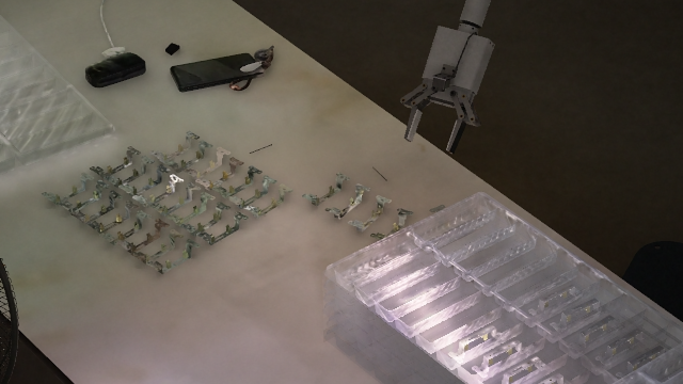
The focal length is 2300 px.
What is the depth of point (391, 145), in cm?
436.5
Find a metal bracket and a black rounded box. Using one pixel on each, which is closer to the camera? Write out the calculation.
Metal bracket: pixel (505, 348), depth: about 362.2 cm
Black rounded box: pixel (110, 65), depth: about 455.6 cm
Compare the depths: 362.2 < 455.6
Closer: metal bracket
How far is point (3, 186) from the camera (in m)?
4.267
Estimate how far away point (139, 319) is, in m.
3.945
